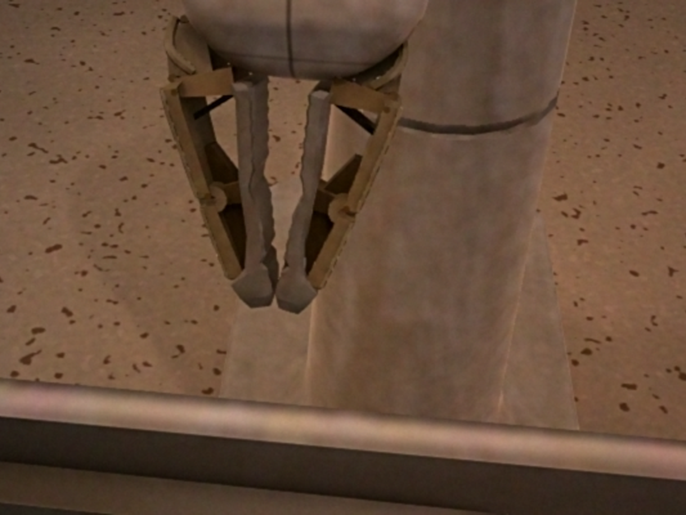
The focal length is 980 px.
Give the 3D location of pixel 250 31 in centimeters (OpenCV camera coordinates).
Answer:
(-3.1, -7.5, 32.7)

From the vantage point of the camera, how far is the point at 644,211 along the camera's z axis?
5.396ft

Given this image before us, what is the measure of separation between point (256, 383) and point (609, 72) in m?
1.308

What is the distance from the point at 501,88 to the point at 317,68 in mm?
291

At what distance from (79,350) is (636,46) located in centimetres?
135.9

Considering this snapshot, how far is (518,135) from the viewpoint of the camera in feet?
2.092

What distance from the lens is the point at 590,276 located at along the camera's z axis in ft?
4.961

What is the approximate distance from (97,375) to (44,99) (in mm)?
711

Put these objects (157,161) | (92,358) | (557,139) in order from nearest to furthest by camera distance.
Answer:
(92,358) < (157,161) < (557,139)

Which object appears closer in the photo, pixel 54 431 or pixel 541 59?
pixel 54 431

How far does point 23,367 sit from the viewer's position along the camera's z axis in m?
1.305

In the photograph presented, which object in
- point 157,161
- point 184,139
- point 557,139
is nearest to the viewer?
point 184,139

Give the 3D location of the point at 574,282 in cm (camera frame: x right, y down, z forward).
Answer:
(35.1, 3.8, 149.9)

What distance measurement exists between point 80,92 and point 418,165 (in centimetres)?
133.3

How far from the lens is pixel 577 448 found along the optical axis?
365mm

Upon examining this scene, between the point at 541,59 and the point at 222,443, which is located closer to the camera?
the point at 222,443

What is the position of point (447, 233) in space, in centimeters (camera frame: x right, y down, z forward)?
(7.1, -1.6, 67.4)

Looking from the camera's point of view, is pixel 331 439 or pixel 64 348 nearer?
pixel 331 439

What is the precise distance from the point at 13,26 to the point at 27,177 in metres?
0.538

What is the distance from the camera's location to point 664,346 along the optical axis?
1.403m

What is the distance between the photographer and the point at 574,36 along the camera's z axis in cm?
210.6

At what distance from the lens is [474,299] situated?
0.722 meters

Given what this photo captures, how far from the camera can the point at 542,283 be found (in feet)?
3.549
